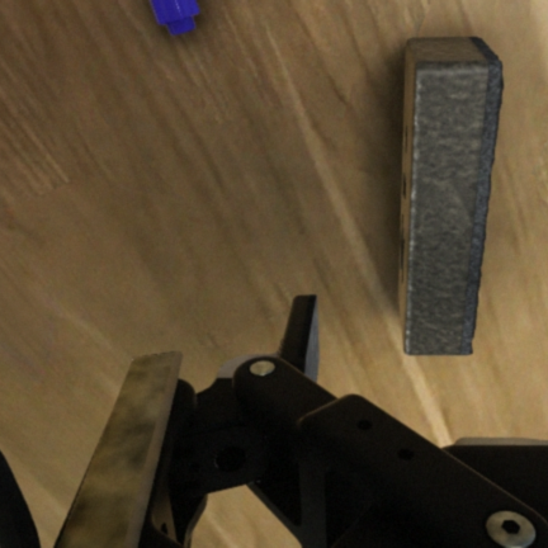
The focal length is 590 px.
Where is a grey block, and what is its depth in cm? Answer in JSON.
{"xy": [456, 168], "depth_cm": 21.1}
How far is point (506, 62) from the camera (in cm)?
24.0
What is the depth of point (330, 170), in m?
0.267
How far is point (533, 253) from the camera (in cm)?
28.6
